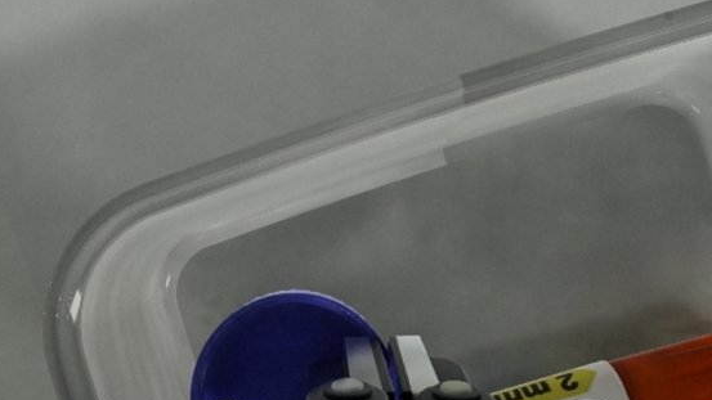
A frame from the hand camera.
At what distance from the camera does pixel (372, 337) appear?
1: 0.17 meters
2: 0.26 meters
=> 1
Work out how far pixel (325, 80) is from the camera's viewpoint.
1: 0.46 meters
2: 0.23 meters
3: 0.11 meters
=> 2
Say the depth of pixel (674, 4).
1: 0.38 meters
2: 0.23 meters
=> 2
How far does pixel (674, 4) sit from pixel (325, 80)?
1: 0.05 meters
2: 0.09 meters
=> 2
